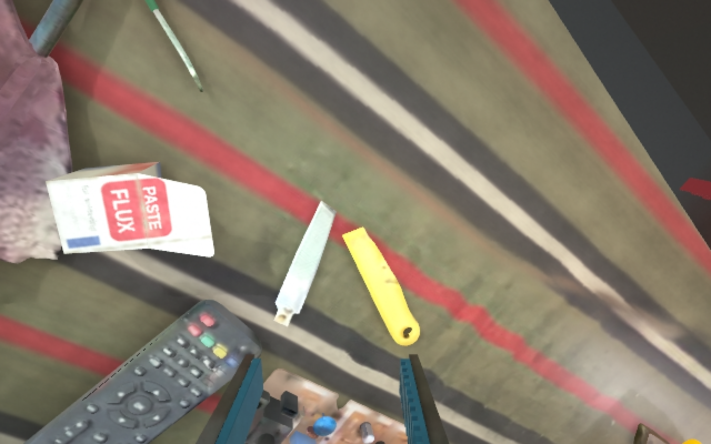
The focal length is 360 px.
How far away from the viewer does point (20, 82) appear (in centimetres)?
14.5

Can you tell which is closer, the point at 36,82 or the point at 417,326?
the point at 36,82

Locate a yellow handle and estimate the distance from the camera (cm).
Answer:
[394,313], 22.3 cm

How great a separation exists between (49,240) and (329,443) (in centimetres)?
20.8

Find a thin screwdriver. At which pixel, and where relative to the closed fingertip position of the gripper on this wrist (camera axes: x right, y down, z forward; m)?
[182, 56], offset (-0.066, -0.136, 0.009)

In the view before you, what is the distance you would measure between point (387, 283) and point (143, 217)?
0.131 metres

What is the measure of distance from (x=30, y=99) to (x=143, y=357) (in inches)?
5.22

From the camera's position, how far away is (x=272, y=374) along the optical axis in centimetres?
22.3

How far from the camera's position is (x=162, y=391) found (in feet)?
0.651

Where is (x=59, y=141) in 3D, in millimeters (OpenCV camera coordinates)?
(-129, -35, 157)

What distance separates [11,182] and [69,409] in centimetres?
12.3

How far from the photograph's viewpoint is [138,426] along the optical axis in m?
0.202

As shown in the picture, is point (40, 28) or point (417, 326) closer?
point (40, 28)

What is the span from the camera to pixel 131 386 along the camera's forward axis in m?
0.193

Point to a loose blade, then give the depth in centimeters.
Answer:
[322,220], 19.7 centimeters

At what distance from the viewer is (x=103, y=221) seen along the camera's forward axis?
150 millimetres

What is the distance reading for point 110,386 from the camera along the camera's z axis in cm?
19.2

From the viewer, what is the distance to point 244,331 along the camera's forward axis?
0.670 ft

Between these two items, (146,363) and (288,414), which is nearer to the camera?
(146,363)

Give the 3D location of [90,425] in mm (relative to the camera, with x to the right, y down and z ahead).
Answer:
(-144, 111, 196)
